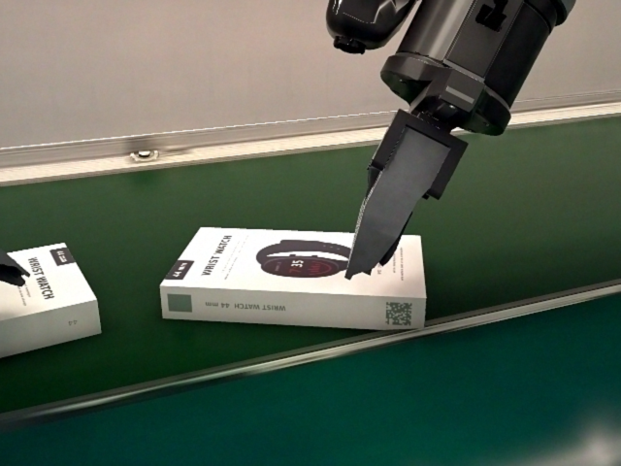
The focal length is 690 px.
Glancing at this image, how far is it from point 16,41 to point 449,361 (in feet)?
1.775

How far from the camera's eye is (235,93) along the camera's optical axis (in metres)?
0.787

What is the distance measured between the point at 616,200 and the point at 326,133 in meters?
0.336

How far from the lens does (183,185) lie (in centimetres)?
68.1

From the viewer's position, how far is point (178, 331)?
0.420 meters

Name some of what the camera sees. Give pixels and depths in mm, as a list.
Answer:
- white watch box (243, 288): 421 mm

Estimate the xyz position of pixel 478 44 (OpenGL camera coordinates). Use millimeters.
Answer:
(82, 92, -337)

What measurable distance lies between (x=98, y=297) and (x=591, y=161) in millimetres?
550

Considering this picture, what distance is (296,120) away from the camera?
0.811 metres

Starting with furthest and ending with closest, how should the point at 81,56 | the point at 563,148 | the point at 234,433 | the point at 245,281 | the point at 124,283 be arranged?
the point at 563,148 → the point at 81,56 → the point at 124,283 → the point at 245,281 → the point at 234,433

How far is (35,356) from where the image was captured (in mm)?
394

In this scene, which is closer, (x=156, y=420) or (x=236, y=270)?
(x=156, y=420)

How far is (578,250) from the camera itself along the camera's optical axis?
0.532 m

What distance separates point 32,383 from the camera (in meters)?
0.369

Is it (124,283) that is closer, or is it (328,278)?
(328,278)

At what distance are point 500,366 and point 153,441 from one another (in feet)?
0.613

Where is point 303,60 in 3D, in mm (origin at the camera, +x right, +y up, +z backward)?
(-8, 200, -804)

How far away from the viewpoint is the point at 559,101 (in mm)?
947
